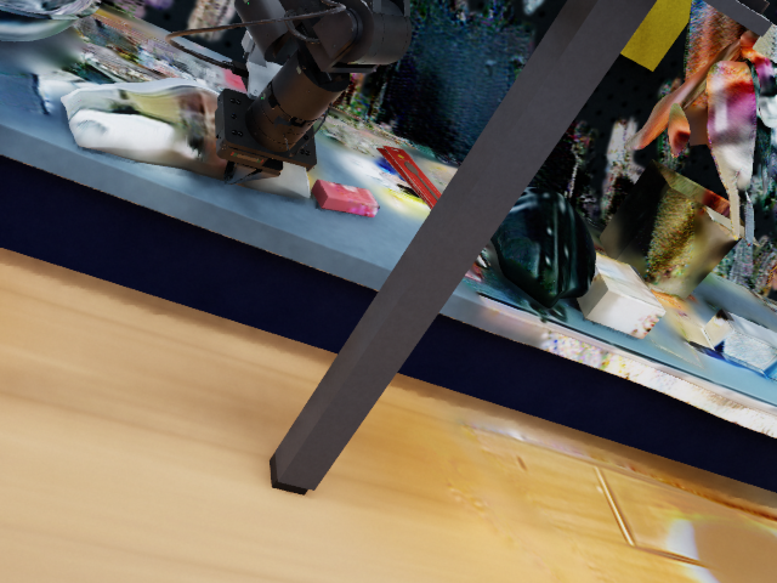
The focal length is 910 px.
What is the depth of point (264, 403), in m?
1.032
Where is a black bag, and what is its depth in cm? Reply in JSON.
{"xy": [551, 238], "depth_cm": 116.3}
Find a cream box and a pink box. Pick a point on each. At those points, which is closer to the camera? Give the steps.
Cream box: at (625, 294), depth ≈ 120.0 cm
Pink box: at (342, 197), depth ≈ 107.2 cm
Compare the depths: 107.2 < 120.0
Closer: pink box
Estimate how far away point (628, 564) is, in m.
1.153
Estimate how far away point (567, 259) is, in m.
1.179
